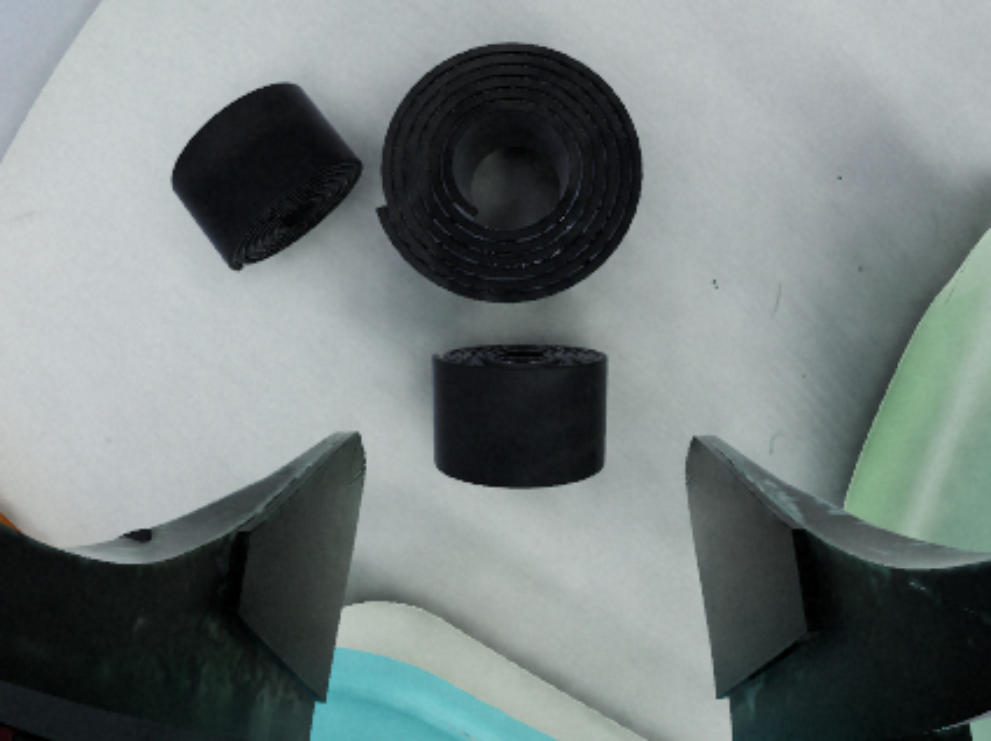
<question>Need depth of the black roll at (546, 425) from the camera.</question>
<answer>approx. 22.0 cm</answer>
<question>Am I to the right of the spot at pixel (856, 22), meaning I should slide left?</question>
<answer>no</answer>
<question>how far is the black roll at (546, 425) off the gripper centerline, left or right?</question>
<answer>right: 0.8 cm</answer>
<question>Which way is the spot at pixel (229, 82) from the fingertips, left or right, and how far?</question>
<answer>left: 13.4 cm</answer>
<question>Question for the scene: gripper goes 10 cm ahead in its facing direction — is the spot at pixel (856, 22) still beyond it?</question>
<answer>yes</answer>
